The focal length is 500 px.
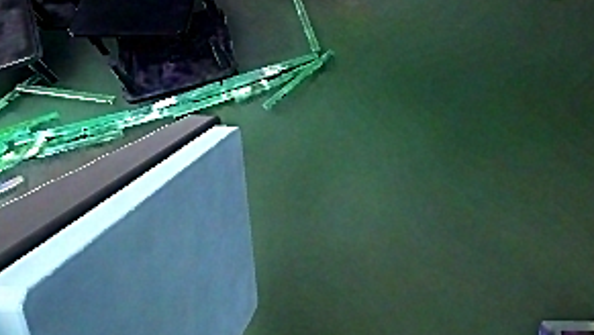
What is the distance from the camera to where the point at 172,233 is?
0.053 m

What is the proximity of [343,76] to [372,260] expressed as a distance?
8.0 cm

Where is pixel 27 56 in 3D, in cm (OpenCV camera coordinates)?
(-9.4, -4.1, 21.5)

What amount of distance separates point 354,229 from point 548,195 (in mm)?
70

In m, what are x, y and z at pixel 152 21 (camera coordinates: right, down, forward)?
(-0.051, -0.055, 0.210)

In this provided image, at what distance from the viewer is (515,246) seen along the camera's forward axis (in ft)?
0.510

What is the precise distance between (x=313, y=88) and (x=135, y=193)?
6.34 inches

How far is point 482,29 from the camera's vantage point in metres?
0.203

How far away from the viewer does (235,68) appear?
214 mm

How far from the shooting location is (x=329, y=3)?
227 millimetres

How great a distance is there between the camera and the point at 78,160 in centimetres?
21.1

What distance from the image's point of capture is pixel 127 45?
226 millimetres

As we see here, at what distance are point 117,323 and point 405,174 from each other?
14.4 cm

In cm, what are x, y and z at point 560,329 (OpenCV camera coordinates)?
(8.1, 5.0, 13.7)

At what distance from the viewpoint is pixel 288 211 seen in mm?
181

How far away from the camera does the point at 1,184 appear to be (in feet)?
0.695
